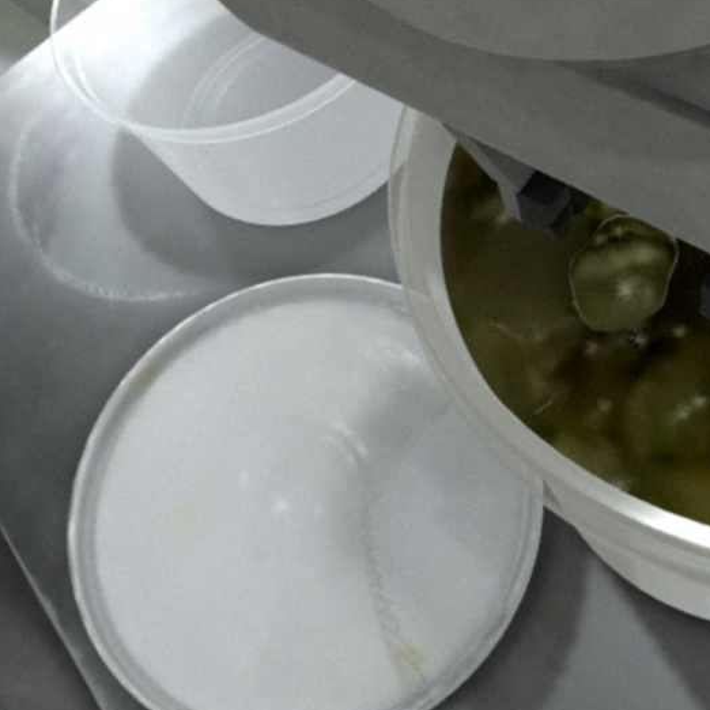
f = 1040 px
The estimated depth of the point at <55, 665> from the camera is 38 centimetres.
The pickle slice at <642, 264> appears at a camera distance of 24 centimetres.
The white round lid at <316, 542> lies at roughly 39 centimetres from the camera.
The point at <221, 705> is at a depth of 38 centimetres.
